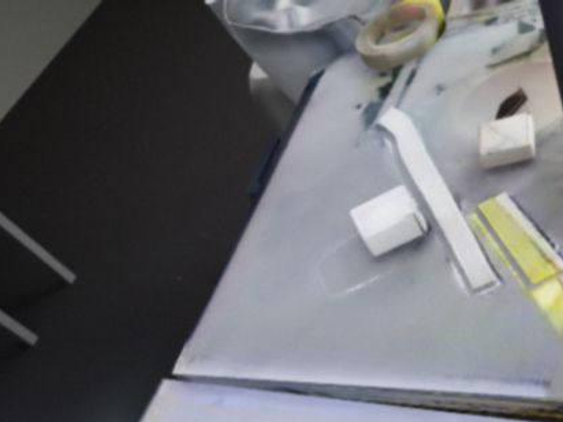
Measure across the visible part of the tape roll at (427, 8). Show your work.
True size ≈ 11.2 cm
Edge pixels: (359, 54), (443, 12)
Size in the image = √((443 − 359)² + (54 − 12)²) = 94 px
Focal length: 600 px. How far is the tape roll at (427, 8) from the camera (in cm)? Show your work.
Distance = focal length × true size ÷ size in the image = 600 × 11.2 ÷ 94 = 71.5 cm
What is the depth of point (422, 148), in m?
0.614
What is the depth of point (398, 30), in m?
0.836
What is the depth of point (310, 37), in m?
0.798
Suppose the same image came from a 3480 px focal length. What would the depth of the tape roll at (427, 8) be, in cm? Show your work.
Distance = focal length × true size ÷ size in the image = 3480 × 11.2 ÷ 94 = 414.6 cm
